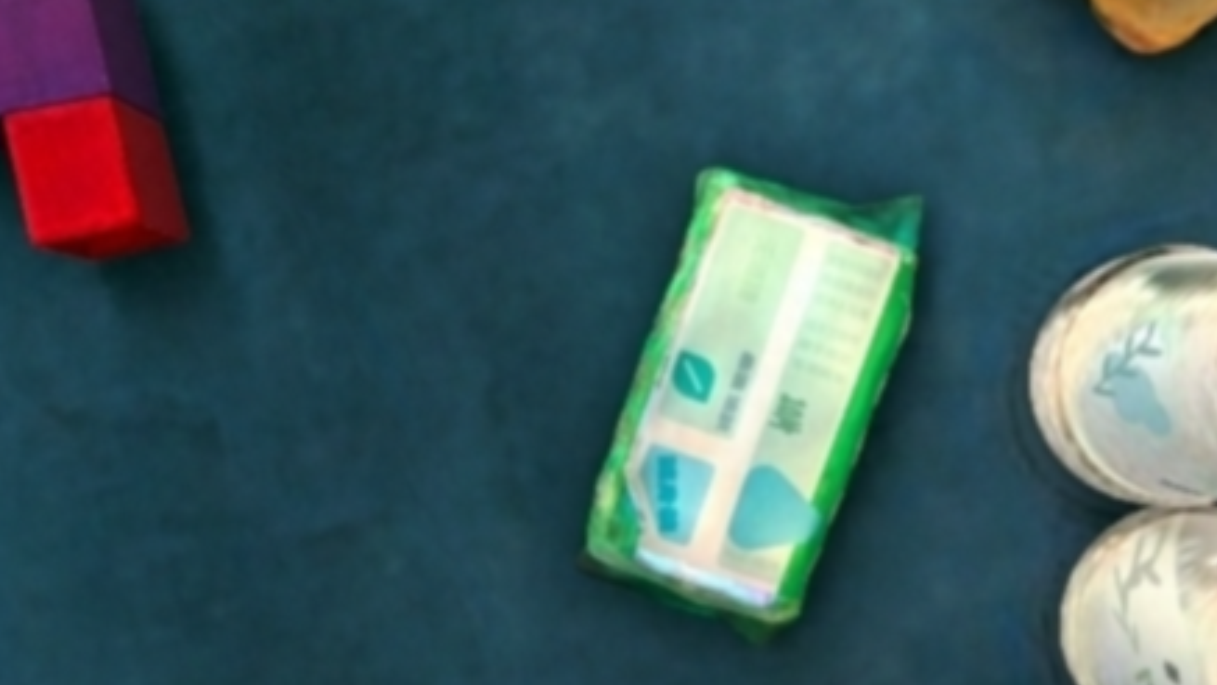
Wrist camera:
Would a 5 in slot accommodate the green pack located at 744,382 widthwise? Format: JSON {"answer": true}
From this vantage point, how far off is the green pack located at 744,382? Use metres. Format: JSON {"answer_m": 0.341}
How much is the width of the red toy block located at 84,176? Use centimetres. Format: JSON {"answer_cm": 4.2}
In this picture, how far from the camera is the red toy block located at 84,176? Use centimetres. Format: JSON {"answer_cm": 33.4}
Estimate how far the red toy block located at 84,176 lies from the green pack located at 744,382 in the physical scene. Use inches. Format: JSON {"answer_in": 7.7}
